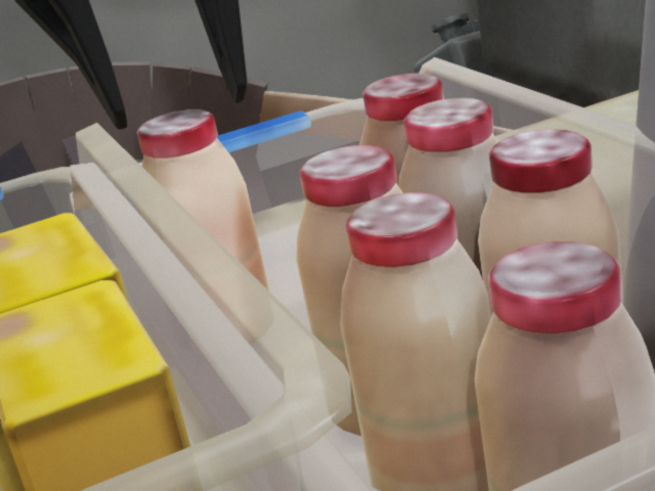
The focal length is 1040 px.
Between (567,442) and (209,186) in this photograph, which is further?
(209,186)

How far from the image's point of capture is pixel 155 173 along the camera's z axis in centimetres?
33.9

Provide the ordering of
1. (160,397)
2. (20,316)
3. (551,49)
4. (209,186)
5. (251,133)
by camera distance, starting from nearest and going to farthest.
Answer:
(160,397) < (20,316) < (209,186) < (251,133) < (551,49)

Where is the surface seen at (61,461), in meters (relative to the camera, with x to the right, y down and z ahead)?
(-0.048, 0.039, 0.190)

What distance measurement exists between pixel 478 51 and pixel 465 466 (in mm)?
775

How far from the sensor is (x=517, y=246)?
0.870ft

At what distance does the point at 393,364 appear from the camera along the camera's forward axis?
24.3 cm

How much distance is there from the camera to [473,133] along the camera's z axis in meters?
0.30

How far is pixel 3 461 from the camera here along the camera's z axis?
0.20m

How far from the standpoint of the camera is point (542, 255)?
21.5 centimetres

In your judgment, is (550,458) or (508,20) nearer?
(550,458)

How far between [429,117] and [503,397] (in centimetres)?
12.0

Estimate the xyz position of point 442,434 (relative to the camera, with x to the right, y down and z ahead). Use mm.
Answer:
(27, 45, 249)

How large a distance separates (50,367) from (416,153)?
141 mm

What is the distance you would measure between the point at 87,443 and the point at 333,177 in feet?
0.36

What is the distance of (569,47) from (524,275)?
1.783 ft

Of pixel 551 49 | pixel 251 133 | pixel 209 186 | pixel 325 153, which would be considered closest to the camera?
pixel 325 153

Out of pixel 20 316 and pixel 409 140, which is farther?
pixel 409 140

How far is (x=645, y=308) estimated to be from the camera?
30.1 cm

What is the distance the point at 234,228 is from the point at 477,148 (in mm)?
90

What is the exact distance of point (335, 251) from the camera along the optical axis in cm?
27.7

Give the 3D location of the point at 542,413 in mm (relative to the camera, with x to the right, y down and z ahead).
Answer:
(42, 33, 203)

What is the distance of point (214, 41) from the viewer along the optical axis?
35.3cm
